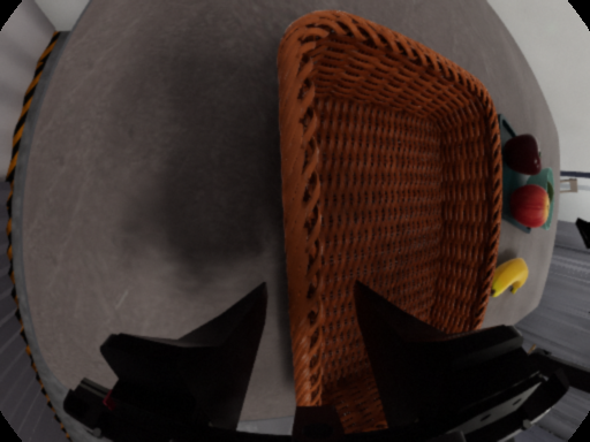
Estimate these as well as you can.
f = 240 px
which one closer to camera, the yellow banana located at (519, 274) or the dark purple fruit located at (527, 153)? Out of the yellow banana located at (519, 274) and the dark purple fruit located at (527, 153), closest to the camera is the dark purple fruit.
which one closer to camera, the red yellow fruit located at (526, 204) or the brown wicker basket located at (474, 253)? Out of the red yellow fruit located at (526, 204) and the brown wicker basket located at (474, 253), closest to the camera is the brown wicker basket.
which one closer to camera, the surface at (153, 122) or the surface at (497, 157)? Out of the surface at (153, 122) and the surface at (497, 157), closest to the camera is the surface at (153, 122).
which one closer to camera, the surface at (363, 202) or the surface at (121, 107)? Out of the surface at (363, 202) and the surface at (121, 107), closest to the camera is the surface at (121, 107).
Give me the depth of the surface at (85, 230). (in centimeters) The distance between the lens and the surface at (85, 230) is 10.8 centimetres.
Length of the straight line joining the surface at (121, 107) and the yellow banana located at (519, 274) (centimeters)? A string stretched from the surface at (121, 107) to the yellow banana located at (519, 274) would measure 51.8 centimetres.
what is distance of the surface at (242, 100) to the camera
(in centimeters) The surface at (242, 100) is at a depth of 13.4 centimetres.
